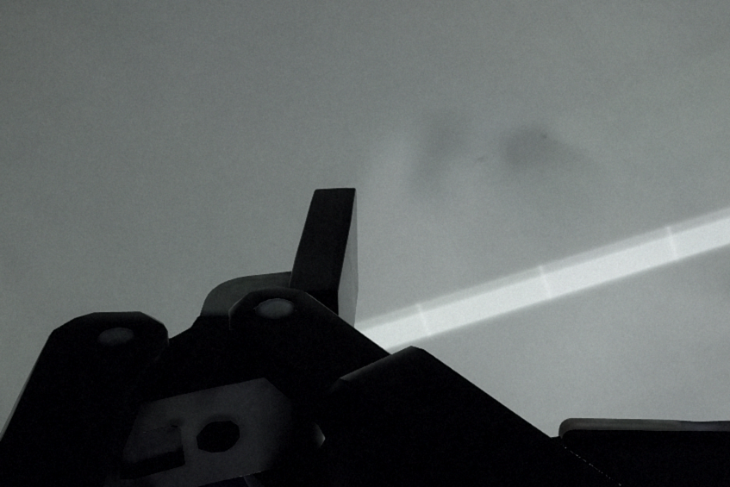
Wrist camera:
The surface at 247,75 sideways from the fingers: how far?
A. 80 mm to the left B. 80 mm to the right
A
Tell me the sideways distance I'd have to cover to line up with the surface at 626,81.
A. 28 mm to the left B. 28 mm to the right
B
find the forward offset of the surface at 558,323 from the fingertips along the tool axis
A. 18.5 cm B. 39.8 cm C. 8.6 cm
C
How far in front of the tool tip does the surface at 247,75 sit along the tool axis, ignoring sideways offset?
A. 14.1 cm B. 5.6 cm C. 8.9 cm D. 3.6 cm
C
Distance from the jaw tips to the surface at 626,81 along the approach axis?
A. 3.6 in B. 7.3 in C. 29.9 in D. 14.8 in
A
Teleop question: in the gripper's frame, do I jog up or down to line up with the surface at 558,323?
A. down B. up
A
